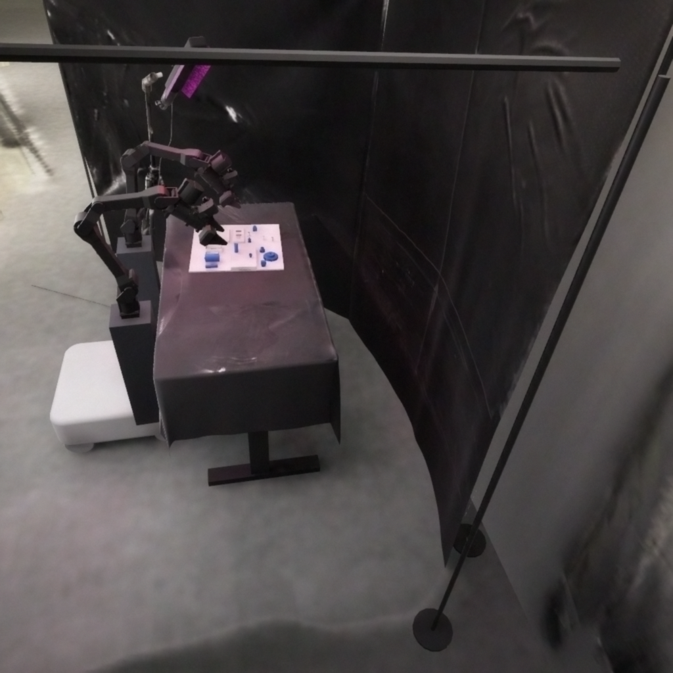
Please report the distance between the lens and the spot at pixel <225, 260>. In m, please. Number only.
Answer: 2.22
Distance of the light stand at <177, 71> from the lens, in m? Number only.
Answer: 1.81
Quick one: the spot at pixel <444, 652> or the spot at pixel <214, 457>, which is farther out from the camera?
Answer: spot at pixel <214, 457>
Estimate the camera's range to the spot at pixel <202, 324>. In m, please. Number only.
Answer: 1.90
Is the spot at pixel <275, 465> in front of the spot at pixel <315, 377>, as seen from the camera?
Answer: Nope
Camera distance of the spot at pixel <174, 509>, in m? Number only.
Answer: 2.16
